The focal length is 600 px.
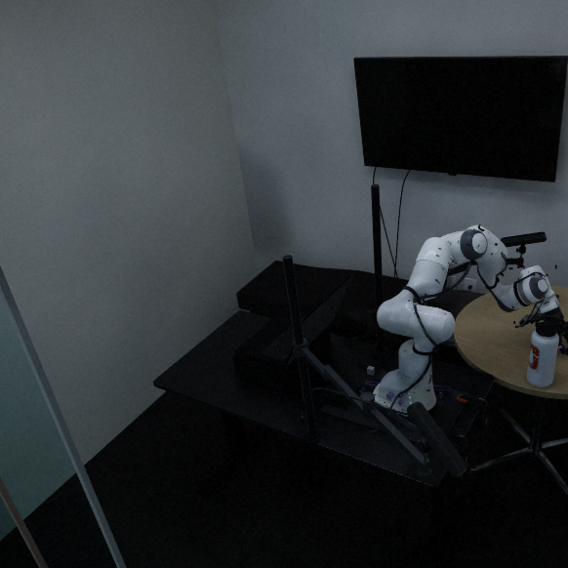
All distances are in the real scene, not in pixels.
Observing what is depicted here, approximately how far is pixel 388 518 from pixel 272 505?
0.53m

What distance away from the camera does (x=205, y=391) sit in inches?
93.33

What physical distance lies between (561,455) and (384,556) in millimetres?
998

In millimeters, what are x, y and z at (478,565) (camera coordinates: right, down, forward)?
(767, 1109, 2317)

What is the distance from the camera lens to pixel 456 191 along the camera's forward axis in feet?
10.16

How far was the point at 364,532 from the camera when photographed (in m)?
2.52

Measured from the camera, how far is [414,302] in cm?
191.6

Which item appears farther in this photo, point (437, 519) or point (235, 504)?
point (235, 504)

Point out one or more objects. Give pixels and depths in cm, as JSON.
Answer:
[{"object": "white bottle", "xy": [539, 348], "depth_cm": 209.1}, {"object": "black desk", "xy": [322, 393], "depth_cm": 219.6}]

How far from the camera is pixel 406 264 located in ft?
11.38

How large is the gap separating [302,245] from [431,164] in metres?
1.08

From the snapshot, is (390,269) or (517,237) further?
(390,269)

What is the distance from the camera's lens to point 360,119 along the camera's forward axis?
3072mm

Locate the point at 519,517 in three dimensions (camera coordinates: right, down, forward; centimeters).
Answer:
(99.3, 98.4, 248.2)

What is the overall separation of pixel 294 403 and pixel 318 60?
184.8 cm

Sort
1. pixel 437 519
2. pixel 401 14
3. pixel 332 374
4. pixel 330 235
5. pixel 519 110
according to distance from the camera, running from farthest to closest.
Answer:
pixel 330 235 → pixel 401 14 → pixel 519 110 → pixel 437 519 → pixel 332 374

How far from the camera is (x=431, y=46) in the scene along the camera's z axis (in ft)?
9.28

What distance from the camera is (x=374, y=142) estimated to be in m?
3.10
